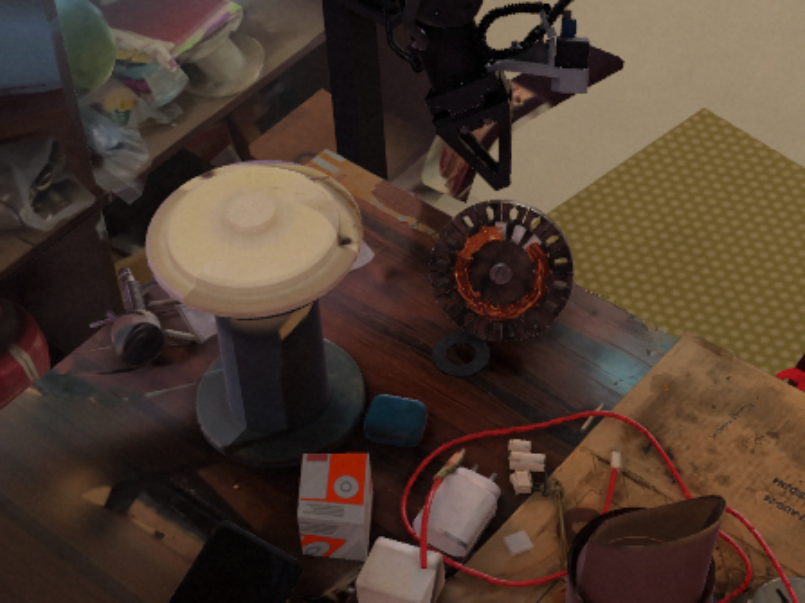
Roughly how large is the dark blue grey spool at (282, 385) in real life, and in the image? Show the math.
Real span ≈ 14.8 cm
Edges: (194, 400), (361, 373)
Apparent span = √((361 - 194)² + (400 - 373)²) = 169 px
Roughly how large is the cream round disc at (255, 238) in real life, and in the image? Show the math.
Real span ≈ 17.5 cm
Edges: (146, 252), (361, 225)
Apparent span = √((361 - 146)² + (252 - 225)²) = 217 px
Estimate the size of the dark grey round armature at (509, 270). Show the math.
Real span ≈ 12.8 cm
Edges: (430, 270), (574, 270)
Apparent span = 574 - 430 = 144 px
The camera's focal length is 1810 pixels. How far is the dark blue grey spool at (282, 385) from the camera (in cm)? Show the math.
Distance from the camera = focal length × real span / apparent span = 1810 × 14.8 / 169 = 158.5 cm
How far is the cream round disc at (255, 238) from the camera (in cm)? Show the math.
Distance from the camera = focal length × real span / apparent span = 1810 × 17.5 / 217 = 146.0 cm
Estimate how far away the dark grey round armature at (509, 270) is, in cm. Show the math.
Distance from the camera = focal length × real span / apparent span = 1810 × 12.8 / 144 = 160.9 cm
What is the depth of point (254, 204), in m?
1.46
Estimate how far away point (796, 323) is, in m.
2.01
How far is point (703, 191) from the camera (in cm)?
217.8
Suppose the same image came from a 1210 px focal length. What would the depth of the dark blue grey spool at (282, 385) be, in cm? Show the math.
Distance from the camera = focal length × real span / apparent span = 1210 × 14.8 / 169 = 106.0 cm
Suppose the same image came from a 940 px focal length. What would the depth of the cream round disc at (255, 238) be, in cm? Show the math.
Distance from the camera = focal length × real span / apparent span = 940 × 17.5 / 217 = 75.8 cm
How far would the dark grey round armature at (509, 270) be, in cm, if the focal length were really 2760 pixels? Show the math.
Distance from the camera = focal length × real span / apparent span = 2760 × 12.8 / 144 = 245.3 cm
